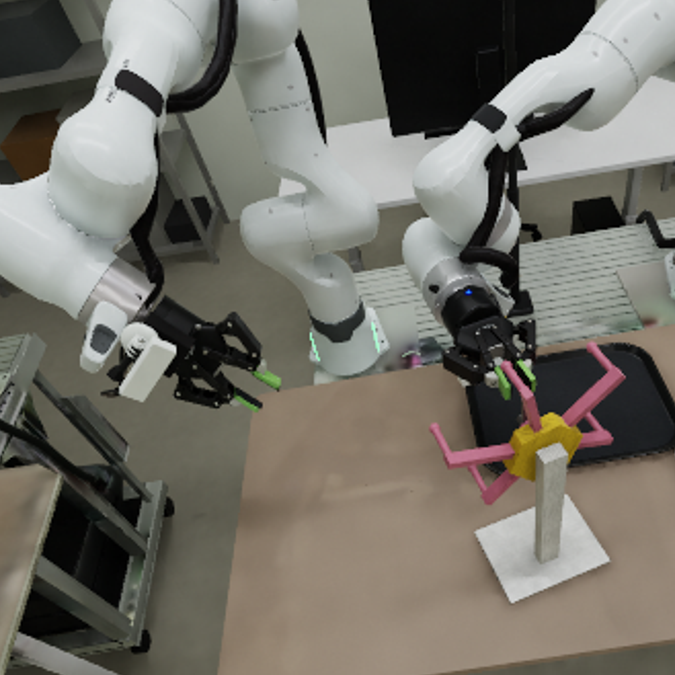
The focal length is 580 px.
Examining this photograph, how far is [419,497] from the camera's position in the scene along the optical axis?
0.917m

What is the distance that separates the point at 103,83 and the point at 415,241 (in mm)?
413

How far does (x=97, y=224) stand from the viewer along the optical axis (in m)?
0.731

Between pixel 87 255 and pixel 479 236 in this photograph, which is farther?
pixel 479 236

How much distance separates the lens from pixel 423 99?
1861 millimetres

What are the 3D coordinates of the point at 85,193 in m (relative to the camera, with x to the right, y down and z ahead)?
(-0.240, -0.130, 0.687)

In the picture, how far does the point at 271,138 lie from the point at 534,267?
2.507 feet

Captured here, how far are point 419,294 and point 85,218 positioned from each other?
3.139 feet

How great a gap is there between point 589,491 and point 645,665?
0.927 meters

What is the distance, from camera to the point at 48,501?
3.540 ft

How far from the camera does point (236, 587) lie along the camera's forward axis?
34.69 inches

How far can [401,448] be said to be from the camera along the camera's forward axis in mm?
1007

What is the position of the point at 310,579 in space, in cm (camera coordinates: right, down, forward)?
(-3.2, 37.7, 85.6)

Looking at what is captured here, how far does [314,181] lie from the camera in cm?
110.5

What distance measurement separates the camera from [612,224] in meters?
2.166

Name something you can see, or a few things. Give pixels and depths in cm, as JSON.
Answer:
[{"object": "stand", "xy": [524, 554], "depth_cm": 77.9}]

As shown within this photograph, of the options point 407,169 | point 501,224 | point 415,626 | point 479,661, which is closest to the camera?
point 479,661

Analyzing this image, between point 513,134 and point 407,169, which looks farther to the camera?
point 407,169
